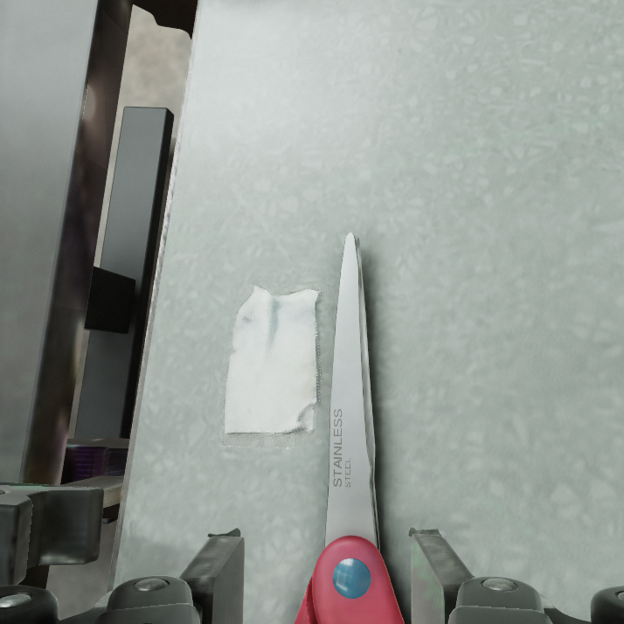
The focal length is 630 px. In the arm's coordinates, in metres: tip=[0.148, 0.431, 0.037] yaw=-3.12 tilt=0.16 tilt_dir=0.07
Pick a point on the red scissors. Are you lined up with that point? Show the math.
Red scissors: at (356, 561)
Spot straight below the gripper: (341, 557)
Offset right in the picture ~ 0.004 m
Offset up in the picture ~ -0.001 m
Picture right, in the arm's axes = (cos(yaw), sin(yaw)) = (cos(-3.12), sin(-3.12)) = (-1.000, -0.022)
Picture up, in the arm's axes = (-sin(yaw), cos(yaw)) = (0.022, -1.000)
Move = offset right * picture right + offset up * picture up = 0.004 * (-1.000, -0.022) + (-0.001) * (0.022, -1.000) = (-0.004, 0.001) m
Goal = tip + move = (0.148, 0.431) + (-0.004, 0.001) = (0.144, 0.432) m
Distance to move = sqrt((-0.004)**2 + 0.001**2) = 0.004 m
Lined up (within 0.02 m)? 0.004 < 0.02, so yes
